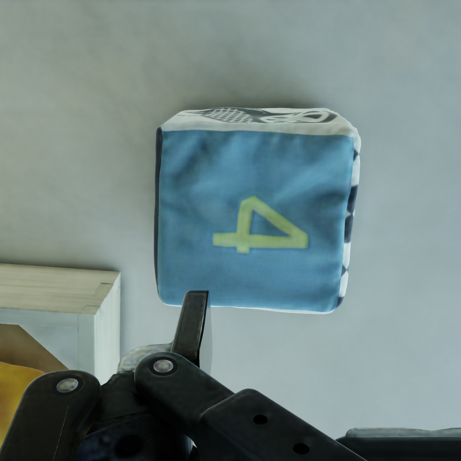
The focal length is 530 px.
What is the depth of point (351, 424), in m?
0.338
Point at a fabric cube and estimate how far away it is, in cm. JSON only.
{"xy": [241, 208], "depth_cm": 21.4}
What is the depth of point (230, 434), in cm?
8.5
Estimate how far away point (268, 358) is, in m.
0.325
